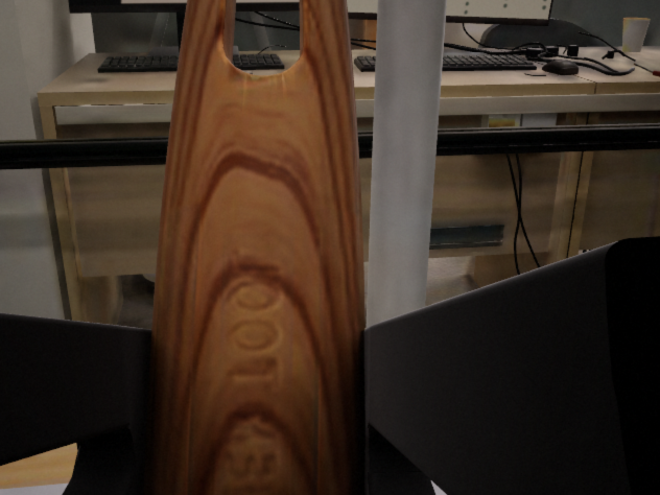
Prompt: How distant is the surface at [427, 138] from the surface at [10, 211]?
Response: 56.2 inches

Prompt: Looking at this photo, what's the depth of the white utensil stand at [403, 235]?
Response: 8.1 inches

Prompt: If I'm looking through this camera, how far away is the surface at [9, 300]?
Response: 59.9 inches

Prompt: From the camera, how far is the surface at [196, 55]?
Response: 3.1 inches

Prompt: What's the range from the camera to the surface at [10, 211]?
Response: 57.0 inches

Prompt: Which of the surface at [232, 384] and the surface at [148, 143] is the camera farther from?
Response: The surface at [148, 143]

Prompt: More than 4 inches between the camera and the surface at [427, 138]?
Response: Yes

